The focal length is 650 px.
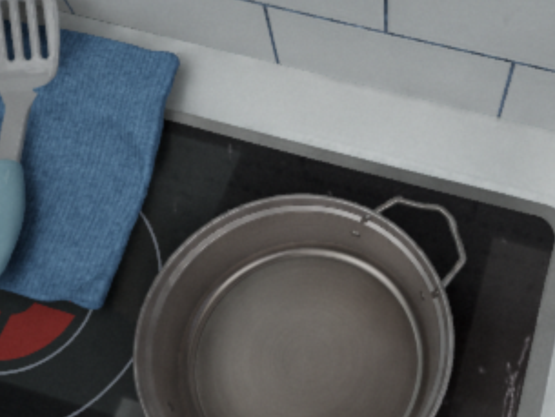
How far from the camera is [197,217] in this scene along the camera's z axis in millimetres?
264

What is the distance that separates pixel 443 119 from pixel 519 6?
67mm

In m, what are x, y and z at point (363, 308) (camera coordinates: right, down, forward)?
(0.032, 0.037, 0.235)

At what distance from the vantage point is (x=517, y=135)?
0.865 ft

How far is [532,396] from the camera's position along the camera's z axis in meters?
0.212

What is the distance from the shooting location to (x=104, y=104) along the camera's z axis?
0.287 metres

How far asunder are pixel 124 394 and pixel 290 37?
15.3 cm

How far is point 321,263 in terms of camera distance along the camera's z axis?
24.6 centimetres

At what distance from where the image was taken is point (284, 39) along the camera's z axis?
0.281m

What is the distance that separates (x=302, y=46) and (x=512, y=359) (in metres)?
0.153

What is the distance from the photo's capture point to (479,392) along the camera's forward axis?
0.216 meters

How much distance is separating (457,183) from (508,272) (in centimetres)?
4.2

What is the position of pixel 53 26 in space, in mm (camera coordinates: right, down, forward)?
(-90, -74, 297)

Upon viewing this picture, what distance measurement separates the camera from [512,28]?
0.734 ft
